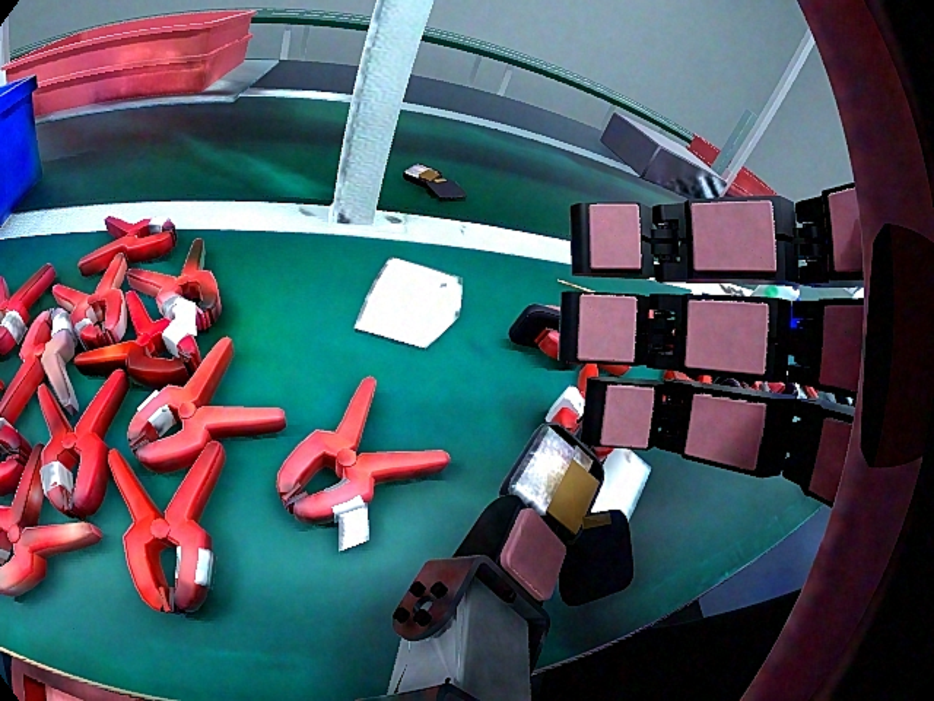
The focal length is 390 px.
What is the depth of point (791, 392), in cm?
31.2
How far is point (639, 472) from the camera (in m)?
0.231
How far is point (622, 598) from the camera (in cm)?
17.4
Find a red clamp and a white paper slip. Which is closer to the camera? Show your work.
Red clamp: at (63, 492), depth ≈ 10.2 cm
White paper slip: at (402, 286), depth ≈ 27.4 cm
Depths: 10.2 < 27.4
Closer to the camera: red clamp
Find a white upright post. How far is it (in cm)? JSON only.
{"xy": [355, 167], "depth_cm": 26.4}
